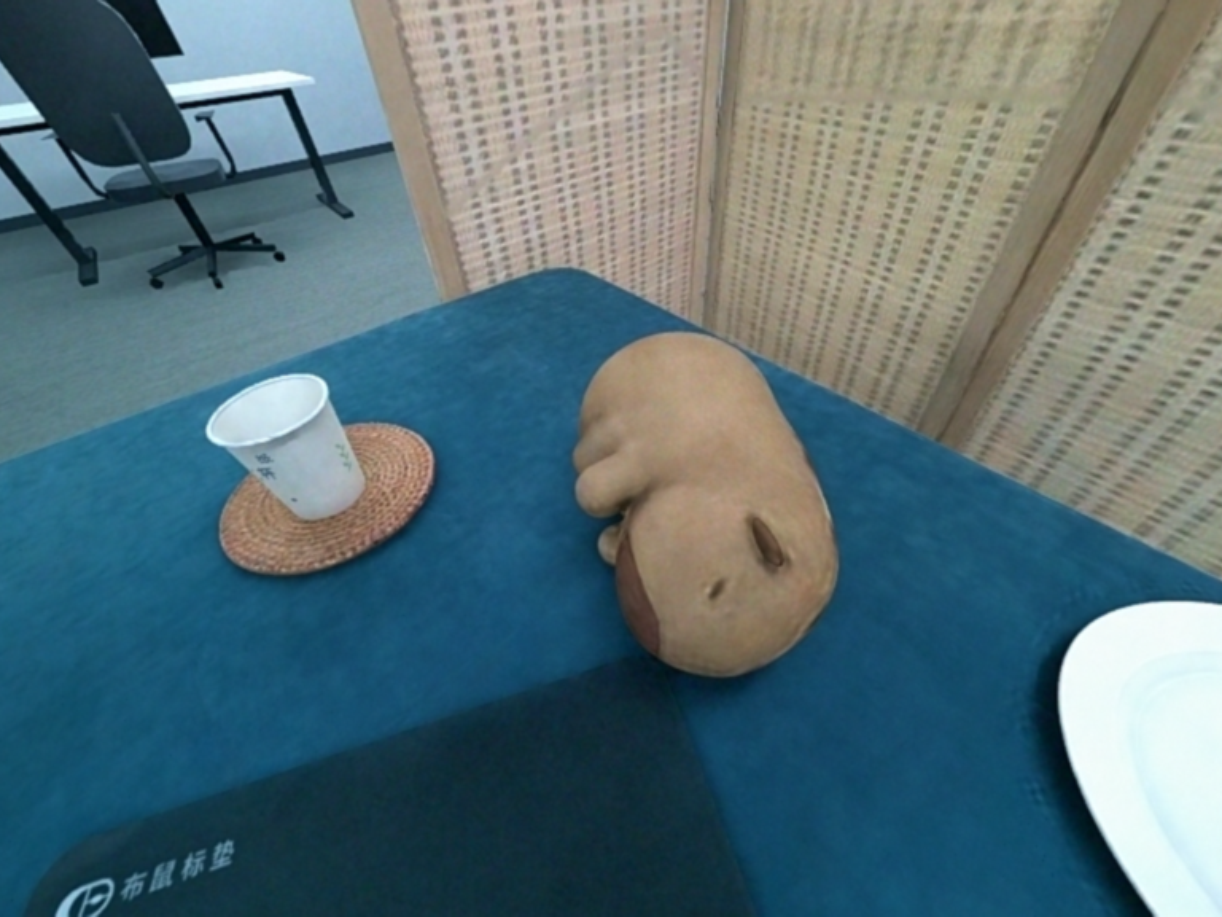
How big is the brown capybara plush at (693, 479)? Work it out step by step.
Actual size ~ 19.1 cm
Endpoints: (638, 340), (766, 664)
Apparent size = sqrt((766 - 638)**2 + (664 - 340)**2) = 348 px
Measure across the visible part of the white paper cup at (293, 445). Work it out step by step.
Actual size ~ 6.7 cm
Endpoints: (262, 482), (330, 403)
Apparent size = sqrt((330 - 262)**2 + (482 - 403)**2) = 104 px
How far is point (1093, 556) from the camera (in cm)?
31.4
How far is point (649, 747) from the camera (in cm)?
24.6
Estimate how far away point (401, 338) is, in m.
0.565
